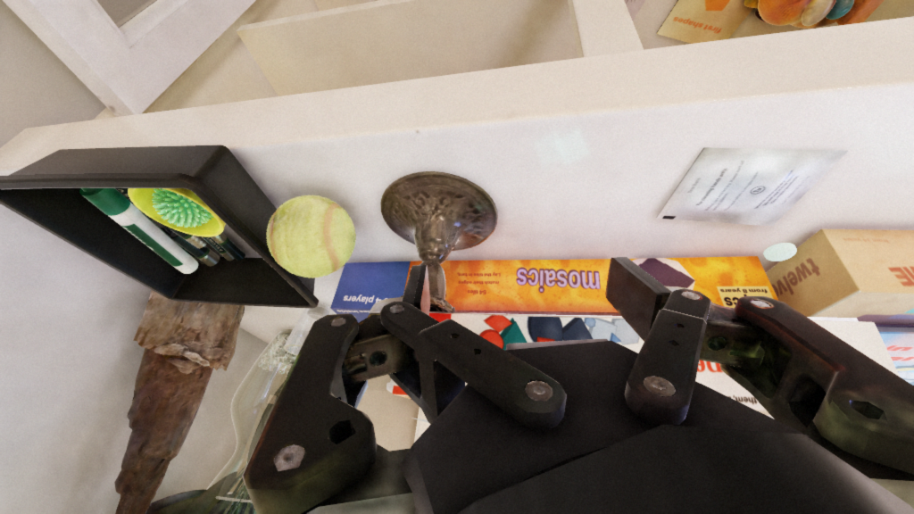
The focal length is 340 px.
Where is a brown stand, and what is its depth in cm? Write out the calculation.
Location: (440, 226)
Edges: (416, 250), (497, 210)
Span in the image = √((497 - 416)² + (250 - 210)²) = 90 px
Physical span ≈ 6.9 cm
Depth = focal length × physical span / span in the image = 340 × 6.9 / 90 = 26.1 cm
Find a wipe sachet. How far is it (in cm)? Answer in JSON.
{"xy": [707, 184], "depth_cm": 22.1}
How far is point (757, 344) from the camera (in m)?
0.111
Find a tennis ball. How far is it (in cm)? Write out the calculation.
Location: (311, 246)
Edges: (277, 207), (344, 264)
Span in the image = √((344 - 277)² + (264 - 207)²) = 88 px
Physical span ≈ 6.2 cm
Depth = focal length × physical span / span in the image = 340 × 6.2 / 88 = 24.0 cm
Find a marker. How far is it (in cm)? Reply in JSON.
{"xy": [140, 227], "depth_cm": 29.1}
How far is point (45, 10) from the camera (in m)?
0.287
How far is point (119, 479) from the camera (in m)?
0.351
